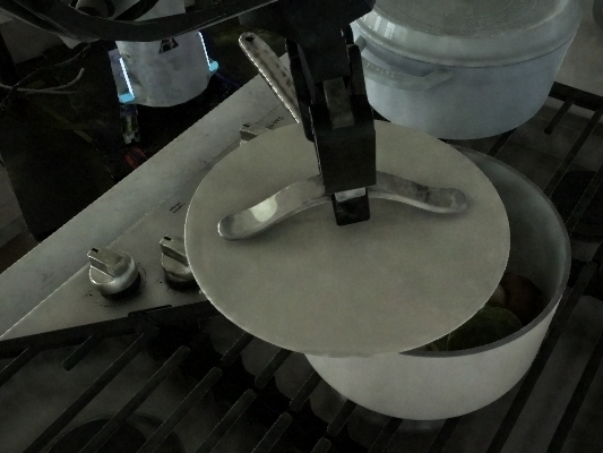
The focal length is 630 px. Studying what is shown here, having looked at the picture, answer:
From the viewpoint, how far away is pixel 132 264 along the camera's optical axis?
0.600m

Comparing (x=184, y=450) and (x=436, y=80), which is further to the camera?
(x=436, y=80)

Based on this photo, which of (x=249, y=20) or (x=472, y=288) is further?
(x=472, y=288)

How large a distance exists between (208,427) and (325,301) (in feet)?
0.819

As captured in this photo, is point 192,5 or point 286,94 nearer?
point 286,94

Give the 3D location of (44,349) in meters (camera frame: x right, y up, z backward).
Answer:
(-0.215, -0.103, -0.536)

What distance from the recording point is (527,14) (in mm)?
616

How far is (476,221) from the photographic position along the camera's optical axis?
388 mm

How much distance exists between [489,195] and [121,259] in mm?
341

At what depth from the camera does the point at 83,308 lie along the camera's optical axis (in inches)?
23.68

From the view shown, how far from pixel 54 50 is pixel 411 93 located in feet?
3.055

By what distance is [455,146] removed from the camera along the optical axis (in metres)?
0.499

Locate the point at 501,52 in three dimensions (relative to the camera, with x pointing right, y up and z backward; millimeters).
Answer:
(185, 161, -578)

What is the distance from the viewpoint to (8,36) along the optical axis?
4.120 feet

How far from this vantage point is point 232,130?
30.92 inches

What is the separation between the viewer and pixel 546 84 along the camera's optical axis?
64.1cm

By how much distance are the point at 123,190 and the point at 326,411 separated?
1.145 feet

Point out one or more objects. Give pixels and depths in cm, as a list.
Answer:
- pot lid [433, 190]: 39.7 cm
